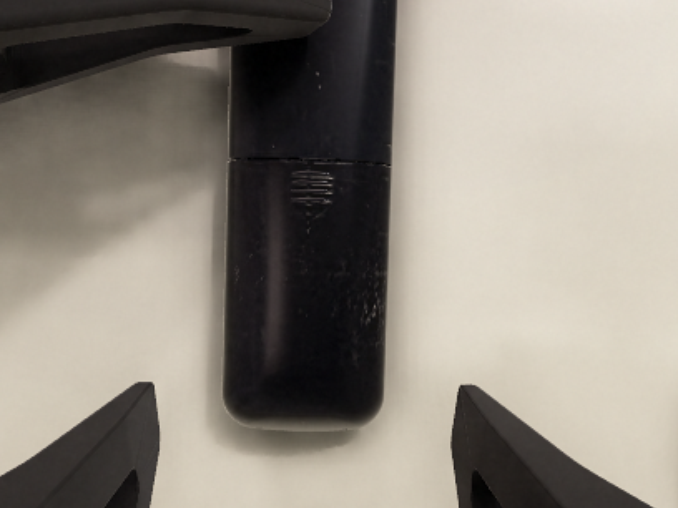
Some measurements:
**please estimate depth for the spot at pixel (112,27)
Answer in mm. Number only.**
106

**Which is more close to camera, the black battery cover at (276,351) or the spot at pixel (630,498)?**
spot at pixel (630,498)

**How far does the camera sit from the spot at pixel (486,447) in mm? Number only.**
97

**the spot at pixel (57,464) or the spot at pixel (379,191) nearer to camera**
spot at pixel (57,464)

